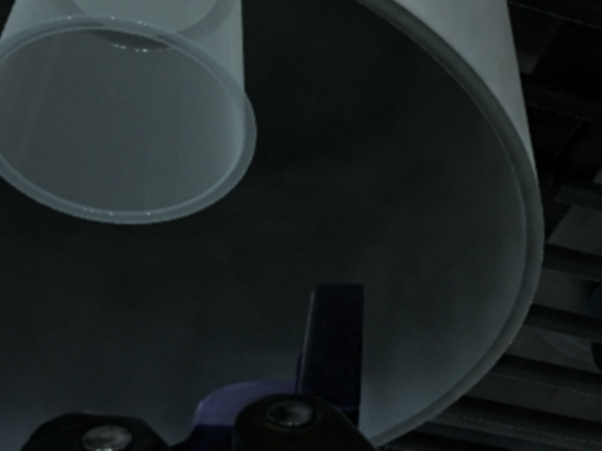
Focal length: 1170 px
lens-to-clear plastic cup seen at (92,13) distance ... 27 centimeters
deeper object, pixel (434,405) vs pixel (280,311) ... pixel (280,311)
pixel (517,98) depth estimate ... 25 centimeters
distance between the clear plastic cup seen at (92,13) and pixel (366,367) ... 13 centimeters
